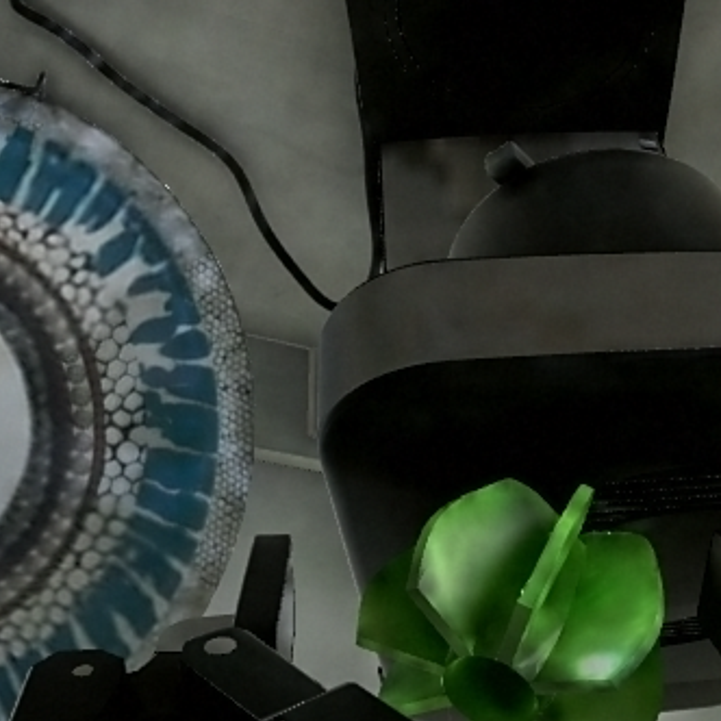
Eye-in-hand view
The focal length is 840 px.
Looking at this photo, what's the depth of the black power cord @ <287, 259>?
51.7 cm or so.

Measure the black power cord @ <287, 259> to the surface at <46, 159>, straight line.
I'd say 16.2 cm.

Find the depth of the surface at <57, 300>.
47.0 cm, roughly.

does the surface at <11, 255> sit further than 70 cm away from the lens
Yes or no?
No.

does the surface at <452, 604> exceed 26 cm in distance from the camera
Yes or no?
No.

